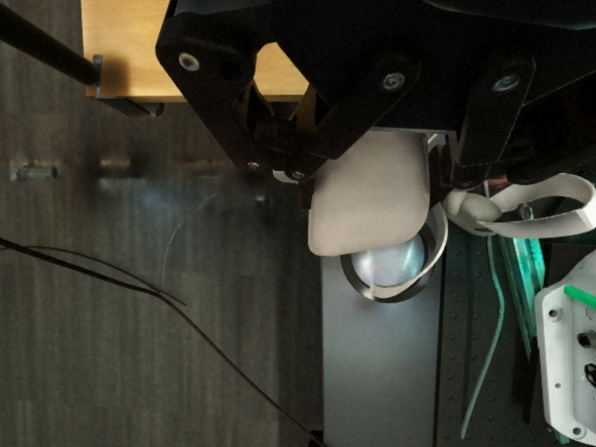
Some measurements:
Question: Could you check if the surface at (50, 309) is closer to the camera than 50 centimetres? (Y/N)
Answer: N

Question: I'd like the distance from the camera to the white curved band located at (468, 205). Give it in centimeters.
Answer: 29.8 centimetres.

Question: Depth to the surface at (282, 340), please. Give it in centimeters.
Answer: It's roughly 114.9 centimetres from the lens.

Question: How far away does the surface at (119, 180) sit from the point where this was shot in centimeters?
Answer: Roughly 111.3 centimetres from the viewpoint.

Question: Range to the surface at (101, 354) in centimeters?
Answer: Its depth is about 118.1 centimetres.

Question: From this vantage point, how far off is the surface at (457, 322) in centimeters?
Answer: 35.0 centimetres, roughly.

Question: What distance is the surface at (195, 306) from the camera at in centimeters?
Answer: Its depth is about 114.8 centimetres.

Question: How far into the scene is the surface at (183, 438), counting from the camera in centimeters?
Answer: The surface at (183, 438) sits about 120.2 centimetres away.

